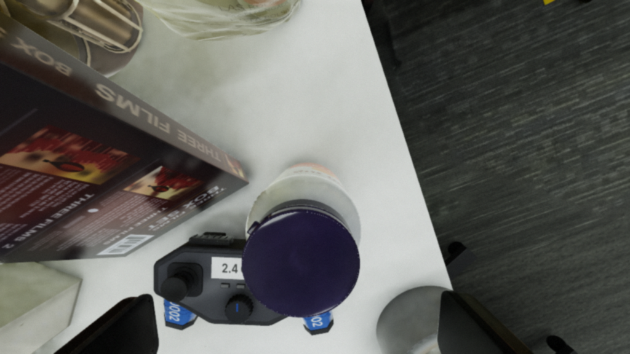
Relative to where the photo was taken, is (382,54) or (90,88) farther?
(382,54)

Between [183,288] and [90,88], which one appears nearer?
[90,88]

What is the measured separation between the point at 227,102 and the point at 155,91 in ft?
0.200

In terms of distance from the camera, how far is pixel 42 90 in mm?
66

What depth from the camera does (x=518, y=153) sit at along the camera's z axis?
36.13 inches

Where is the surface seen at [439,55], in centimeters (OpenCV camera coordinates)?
(52.6, -51.3, 84.7)

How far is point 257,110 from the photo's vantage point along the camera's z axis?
17.3cm

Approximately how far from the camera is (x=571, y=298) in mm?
1044

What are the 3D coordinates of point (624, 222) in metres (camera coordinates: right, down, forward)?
(1.505, 0.223, 0.977)

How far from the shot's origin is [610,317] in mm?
1065

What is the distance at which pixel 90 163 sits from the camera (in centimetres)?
9.5

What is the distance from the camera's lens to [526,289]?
3.392ft

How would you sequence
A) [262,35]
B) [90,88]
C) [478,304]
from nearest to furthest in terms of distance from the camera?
[478,304]
[90,88]
[262,35]

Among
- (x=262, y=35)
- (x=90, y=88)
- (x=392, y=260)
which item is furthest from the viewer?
(x=392, y=260)

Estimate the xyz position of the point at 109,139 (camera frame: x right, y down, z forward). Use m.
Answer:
(-0.091, -0.017, 0.089)

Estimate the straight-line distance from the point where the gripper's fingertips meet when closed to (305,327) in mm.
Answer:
145

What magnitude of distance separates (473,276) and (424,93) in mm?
939

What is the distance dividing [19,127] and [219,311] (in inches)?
6.02

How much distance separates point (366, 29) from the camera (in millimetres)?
164

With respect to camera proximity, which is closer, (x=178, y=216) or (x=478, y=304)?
(x=478, y=304)

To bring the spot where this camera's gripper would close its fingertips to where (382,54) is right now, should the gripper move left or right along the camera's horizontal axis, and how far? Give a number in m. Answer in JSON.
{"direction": "right", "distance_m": 0.288}

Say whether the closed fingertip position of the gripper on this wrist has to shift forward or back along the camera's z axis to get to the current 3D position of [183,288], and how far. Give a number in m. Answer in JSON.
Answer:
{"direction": "forward", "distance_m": 0.068}

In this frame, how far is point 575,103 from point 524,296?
95.9 cm

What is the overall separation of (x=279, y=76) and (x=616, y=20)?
1.544 metres

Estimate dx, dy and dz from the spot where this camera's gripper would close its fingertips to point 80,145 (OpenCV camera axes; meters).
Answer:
(-0.096, -0.055, 0.012)

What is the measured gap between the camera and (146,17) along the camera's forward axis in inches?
6.34

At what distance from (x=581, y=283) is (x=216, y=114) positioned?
5.880 feet
